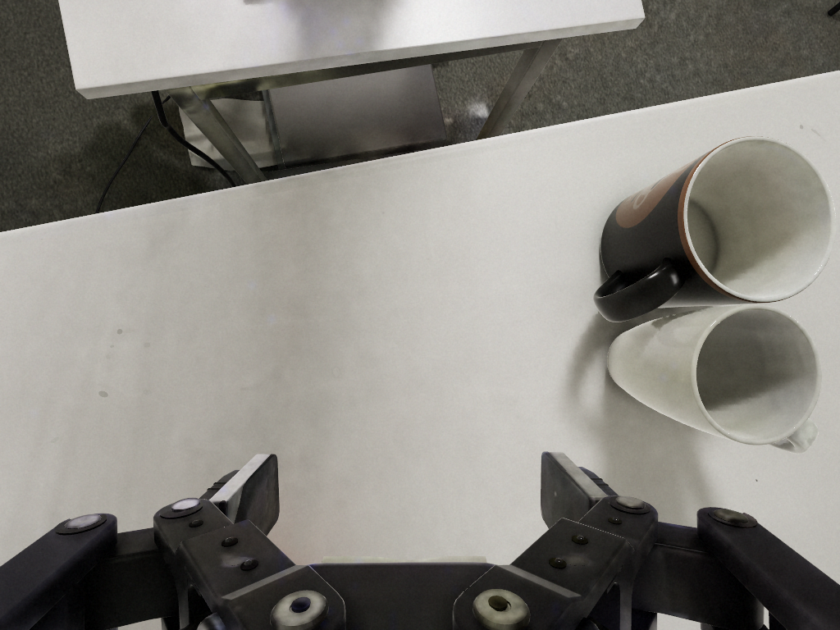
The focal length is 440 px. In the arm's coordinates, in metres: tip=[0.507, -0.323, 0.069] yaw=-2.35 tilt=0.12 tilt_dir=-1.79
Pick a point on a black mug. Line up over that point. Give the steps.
Black mug: at (774, 198)
Going straight down, the gripper lands at: (393, 401)
Gap right in the image ≈ 0.229 m
Gap up in the image ≈ 0.129 m
Image right, in the arm's axes = (cos(yaw), sin(yaw)) = (cos(-2.35), sin(-2.35)) = (-0.703, -0.711)
Image up, in the arm's axes = (-sin(yaw), cos(yaw)) = (0.711, -0.703)
Move = gap right * image right + gap up * image up = 0.229 * (-0.703, -0.711) + 0.129 * (0.711, -0.703) = (-0.069, -0.254) m
Target = tip + move = (0.507, -0.323) + (-0.069, -0.254) = (0.438, -0.577) m
Distance to move = sqrt((-0.069)^2 + (-0.254)^2) = 0.263 m
Lined up before moving (within 0.02 m)? 0.263 >= 0.02, so no
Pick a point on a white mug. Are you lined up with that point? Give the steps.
White mug: at (668, 362)
Going straight down, the gripper lands at: (393, 401)
Gap right in the image ≈ 0.142 m
Gap up in the image ≈ 0.032 m
Image right, in the arm's axes = (cos(yaw), sin(yaw)) = (cos(-2.35), sin(-2.35)) = (-0.703, -0.711)
Image up, in the arm's axes = (-sin(yaw), cos(yaw)) = (0.711, -0.703)
Move = gap right * image right + gap up * image up = 0.142 * (-0.703, -0.711) + 0.032 * (0.711, -0.703) = (-0.077, -0.123) m
Target = tip + move = (0.507, -0.323) + (-0.077, -0.123) = (0.430, -0.446) m
Distance to move = sqrt((-0.077)^2 + (-0.123)^2) = 0.145 m
Lined up (within 0.02 m)? 0.145 >= 0.02, so no
